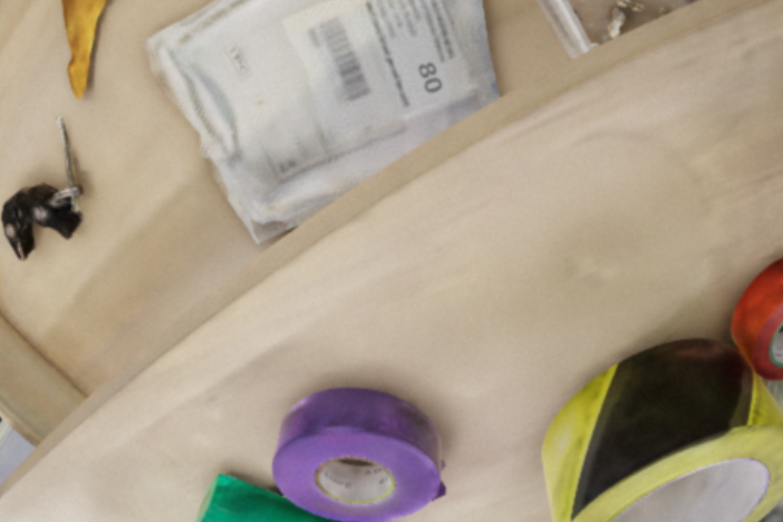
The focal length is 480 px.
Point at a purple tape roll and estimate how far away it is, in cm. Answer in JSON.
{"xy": [347, 411], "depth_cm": 17.5}
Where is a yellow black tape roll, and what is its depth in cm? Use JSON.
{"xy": [698, 408], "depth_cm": 14.8}
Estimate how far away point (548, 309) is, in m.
0.17
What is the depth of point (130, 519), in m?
0.26
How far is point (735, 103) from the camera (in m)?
0.12
